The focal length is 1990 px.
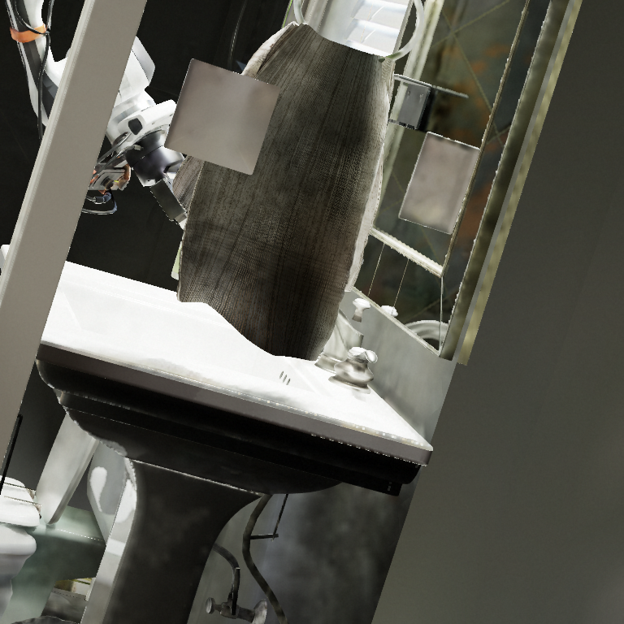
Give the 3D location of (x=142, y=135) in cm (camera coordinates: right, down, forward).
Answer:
(-25.1, -26.2, 295.2)

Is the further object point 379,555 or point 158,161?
point 158,161

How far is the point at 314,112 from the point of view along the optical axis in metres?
2.557

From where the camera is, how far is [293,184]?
8.407 ft

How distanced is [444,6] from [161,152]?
51.5cm

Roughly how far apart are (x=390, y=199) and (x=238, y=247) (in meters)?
0.566

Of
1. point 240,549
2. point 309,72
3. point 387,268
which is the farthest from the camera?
point 240,549

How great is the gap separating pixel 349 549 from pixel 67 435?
1066 millimetres

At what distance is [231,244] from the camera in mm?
2602

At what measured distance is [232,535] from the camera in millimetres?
3539

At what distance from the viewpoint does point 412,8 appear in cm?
325.1

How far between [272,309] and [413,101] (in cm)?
65.8

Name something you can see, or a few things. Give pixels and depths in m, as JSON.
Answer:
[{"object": "toilet lid", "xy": [62, 467], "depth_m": 3.692}, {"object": "hand towel", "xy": [317, 162], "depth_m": 2.557}]

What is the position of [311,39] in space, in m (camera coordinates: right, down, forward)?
(-0.001, -0.348, 2.550)

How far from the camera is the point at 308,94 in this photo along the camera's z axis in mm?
2558

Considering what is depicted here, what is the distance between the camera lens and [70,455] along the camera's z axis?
12.040 feet

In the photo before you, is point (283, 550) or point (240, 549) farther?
point (240, 549)

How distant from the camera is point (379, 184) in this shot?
261.5 centimetres
